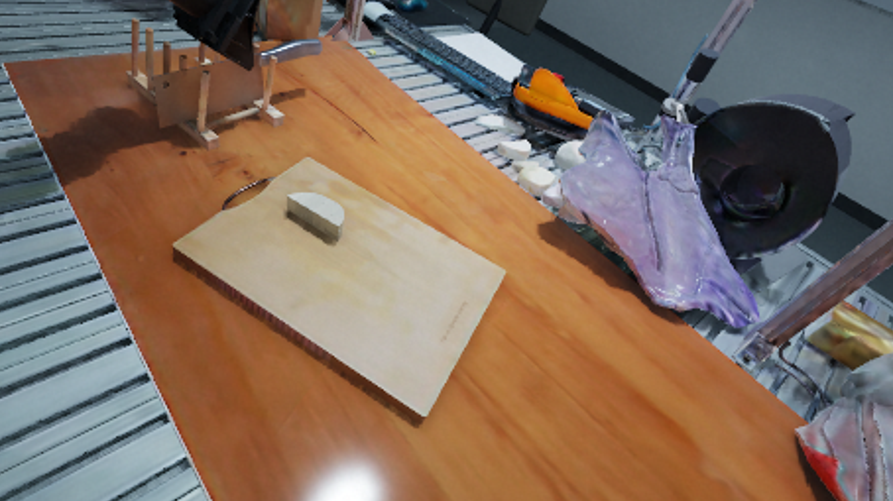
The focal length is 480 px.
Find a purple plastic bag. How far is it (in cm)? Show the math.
Pixel: (618, 201)
Opposite edges: (611, 112), (680, 312)
Span in the image = sqrt((680 - 611)**2 + (312 - 112)**2) = 212 px
Actual span ~ 29.1 cm
Distance = focal length * actual span / span in the image = 480 * 29.1 / 212 = 65.9 cm
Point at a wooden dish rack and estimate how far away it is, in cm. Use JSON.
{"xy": [266, 114], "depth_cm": 76.2}
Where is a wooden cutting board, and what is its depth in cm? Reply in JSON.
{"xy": [419, 278], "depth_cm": 58.3}
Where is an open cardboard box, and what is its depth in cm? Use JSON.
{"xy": [301, 16], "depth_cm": 99.2}
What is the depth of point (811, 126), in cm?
64.8
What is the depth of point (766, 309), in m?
0.737
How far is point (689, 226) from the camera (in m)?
0.659
